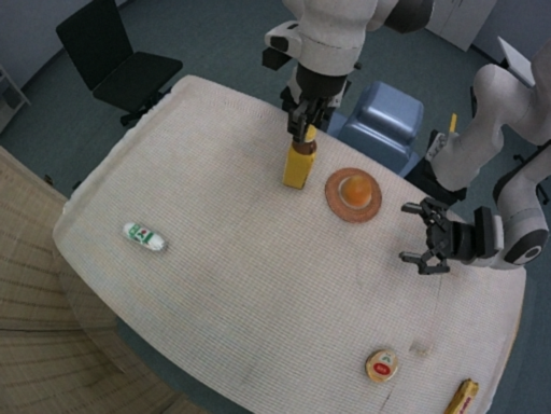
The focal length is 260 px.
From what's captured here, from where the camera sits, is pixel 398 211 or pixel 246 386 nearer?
pixel 246 386

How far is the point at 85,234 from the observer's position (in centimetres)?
56.7

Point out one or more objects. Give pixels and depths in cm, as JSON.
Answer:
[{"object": "yellow gold snack packet", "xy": [455, 406], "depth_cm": 40.5}, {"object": "drink bottle", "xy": [295, 179], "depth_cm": 59.8}, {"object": "orange jelly cup", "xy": [349, 191], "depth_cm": 60.6}, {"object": "brown woven coaster", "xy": [339, 210], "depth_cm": 62.5}, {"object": "round gold tin", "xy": [381, 369], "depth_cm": 46.8}, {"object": "office chair", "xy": [102, 71], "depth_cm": 116.5}]

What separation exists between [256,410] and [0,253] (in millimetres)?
768

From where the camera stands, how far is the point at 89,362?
26.73 inches

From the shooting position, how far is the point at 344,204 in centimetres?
63.2

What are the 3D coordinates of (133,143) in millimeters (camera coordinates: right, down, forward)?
(-428, -190, 679)

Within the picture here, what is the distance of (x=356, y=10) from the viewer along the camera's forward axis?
0.688ft

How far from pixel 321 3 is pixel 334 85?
0.418 ft

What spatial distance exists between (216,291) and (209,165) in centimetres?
32.4

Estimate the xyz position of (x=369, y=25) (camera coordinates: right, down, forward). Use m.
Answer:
(0.208, -0.400, 0.442)

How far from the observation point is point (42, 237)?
543 mm

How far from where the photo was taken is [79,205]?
0.596m

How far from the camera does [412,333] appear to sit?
52.0 centimetres

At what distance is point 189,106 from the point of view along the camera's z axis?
0.739 metres

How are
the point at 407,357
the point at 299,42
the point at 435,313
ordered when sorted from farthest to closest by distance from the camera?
1. the point at 435,313
2. the point at 407,357
3. the point at 299,42

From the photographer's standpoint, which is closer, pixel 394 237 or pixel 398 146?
pixel 394 237

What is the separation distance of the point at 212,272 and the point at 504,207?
25.23 inches
